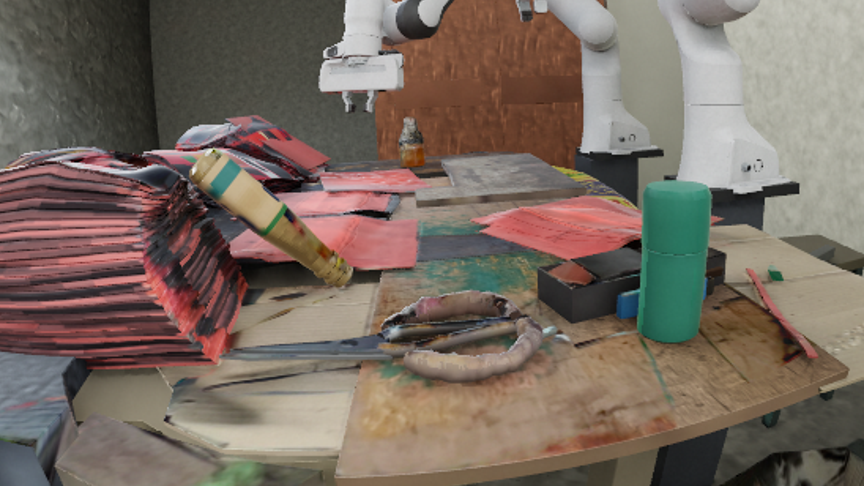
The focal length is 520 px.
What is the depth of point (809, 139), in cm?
167.1
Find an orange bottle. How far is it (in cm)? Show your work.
Location: (407, 139)
Endpoints: (409, 119), (412, 167)
Size in pixels = sqrt((412 - 409)**2 + (167 - 119)**2) = 48 px
Actual size ~ 11.6 cm
Depth = focal length * actual size / size in pixels = 520 * 11.6 / 48 = 125.7 cm
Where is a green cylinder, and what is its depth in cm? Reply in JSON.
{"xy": [667, 317], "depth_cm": 31.6}
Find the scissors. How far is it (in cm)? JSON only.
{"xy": [424, 354], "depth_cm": 32.1}
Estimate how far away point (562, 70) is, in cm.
217.9
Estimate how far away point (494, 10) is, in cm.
219.9
